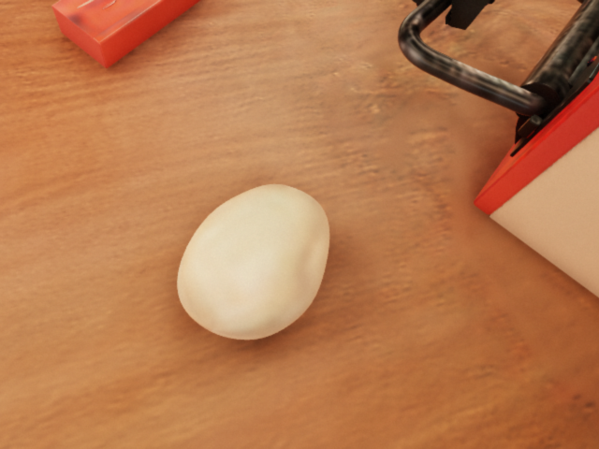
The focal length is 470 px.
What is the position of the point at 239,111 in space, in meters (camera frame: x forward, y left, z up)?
(0.202, 0.026, 0.048)

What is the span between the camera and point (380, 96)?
0.22 meters

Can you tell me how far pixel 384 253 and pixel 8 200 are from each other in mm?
140

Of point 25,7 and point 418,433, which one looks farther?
point 25,7

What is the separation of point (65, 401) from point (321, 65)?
0.17 metres

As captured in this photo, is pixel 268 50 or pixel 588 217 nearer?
pixel 588 217

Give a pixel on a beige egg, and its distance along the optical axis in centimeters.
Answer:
[226, 278], 13.8 centimeters

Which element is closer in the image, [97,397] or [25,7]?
[97,397]

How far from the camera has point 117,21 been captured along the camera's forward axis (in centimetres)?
19.2

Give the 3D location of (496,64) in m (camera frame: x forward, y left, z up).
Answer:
(0.237, -0.099, 0.081)

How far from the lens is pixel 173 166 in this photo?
18.7 centimetres

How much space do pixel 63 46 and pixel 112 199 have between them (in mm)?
77

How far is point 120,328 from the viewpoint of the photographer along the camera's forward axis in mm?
159

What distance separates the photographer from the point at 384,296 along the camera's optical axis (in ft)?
0.58

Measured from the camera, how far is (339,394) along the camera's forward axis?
16.1cm

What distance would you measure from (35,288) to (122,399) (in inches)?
1.90

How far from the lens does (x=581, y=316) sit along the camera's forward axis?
18.7 cm

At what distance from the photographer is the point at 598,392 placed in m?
0.18
